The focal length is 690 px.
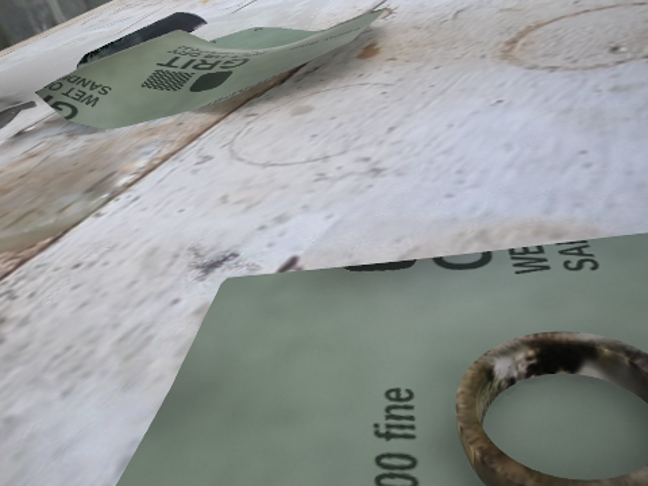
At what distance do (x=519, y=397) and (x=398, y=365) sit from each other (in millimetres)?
19

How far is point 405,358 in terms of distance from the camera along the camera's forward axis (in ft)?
0.34

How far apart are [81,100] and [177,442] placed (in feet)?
0.64

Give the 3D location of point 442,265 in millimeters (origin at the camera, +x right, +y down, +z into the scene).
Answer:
(21, 4, 121)

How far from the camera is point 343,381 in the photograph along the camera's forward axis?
102 millimetres

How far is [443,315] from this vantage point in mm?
109

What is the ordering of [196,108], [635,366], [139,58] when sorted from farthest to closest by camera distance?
[139,58], [196,108], [635,366]

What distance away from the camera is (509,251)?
0.392ft

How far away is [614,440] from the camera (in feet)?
0.27

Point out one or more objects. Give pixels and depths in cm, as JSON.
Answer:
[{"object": "curled green sandpaper", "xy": [134, 68], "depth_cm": 27.1}]

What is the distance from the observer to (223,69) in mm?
262

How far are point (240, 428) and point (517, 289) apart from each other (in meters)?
0.05

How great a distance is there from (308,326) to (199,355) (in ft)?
0.06

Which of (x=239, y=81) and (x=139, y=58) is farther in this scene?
(x=139, y=58)

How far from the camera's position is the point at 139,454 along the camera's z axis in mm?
99

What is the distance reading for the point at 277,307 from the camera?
0.12m

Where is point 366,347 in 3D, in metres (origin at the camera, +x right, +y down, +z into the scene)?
(0.007, 0.016, 0.107)

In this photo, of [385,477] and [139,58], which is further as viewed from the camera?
[139,58]
